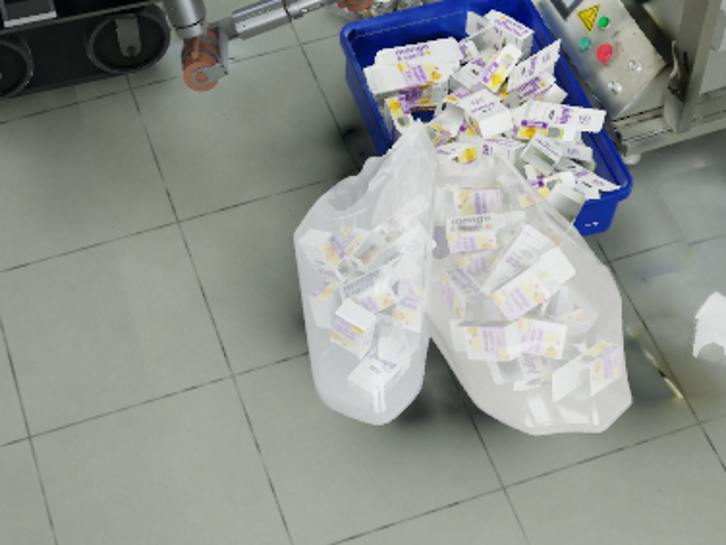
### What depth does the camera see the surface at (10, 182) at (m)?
2.93 m

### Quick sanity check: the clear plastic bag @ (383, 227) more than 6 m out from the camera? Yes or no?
no

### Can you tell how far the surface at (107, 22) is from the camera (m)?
2.96 m

